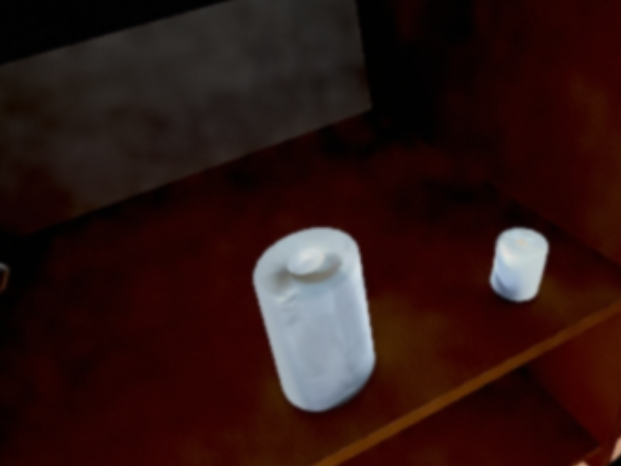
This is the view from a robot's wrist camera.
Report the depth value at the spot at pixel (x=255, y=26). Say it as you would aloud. One hundred centimetres.
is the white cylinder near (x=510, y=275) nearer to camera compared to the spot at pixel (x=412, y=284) Yep.
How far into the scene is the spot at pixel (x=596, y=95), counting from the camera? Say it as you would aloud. Fifty-three centimetres.
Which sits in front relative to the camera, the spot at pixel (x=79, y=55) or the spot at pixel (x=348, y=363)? The spot at pixel (x=348, y=363).
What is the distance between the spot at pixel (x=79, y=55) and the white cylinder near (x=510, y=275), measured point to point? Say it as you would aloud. Eighty-six centimetres.
